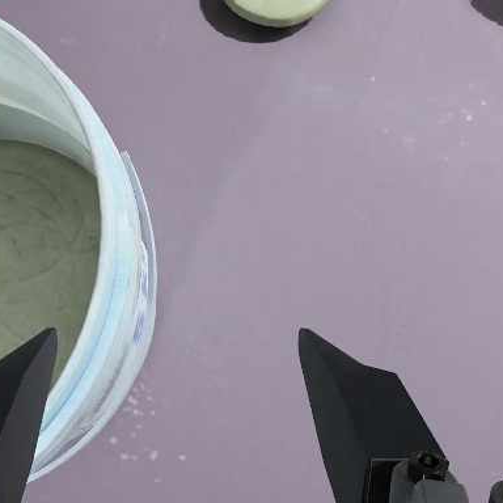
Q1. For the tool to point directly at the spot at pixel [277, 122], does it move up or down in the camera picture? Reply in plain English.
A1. The gripper should go up.

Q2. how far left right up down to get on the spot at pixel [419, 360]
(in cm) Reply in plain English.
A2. 13.4 cm to the right and 10.7 cm down, roughly.

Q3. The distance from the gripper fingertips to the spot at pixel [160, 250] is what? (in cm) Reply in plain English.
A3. 23.6 cm in a straight line.

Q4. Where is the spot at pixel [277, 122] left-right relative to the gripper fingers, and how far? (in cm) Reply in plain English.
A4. Maybe 6.1 cm to the right.

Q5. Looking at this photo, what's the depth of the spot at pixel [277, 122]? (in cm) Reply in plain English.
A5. The camera is 40.5 cm from the spot at pixel [277, 122].

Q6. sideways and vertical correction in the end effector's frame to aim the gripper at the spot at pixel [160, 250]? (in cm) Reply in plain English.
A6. To line the gripper up with the spot at pixel [160, 250] in its own frame, it should move 1.0 cm to the left and 6.1 cm down.

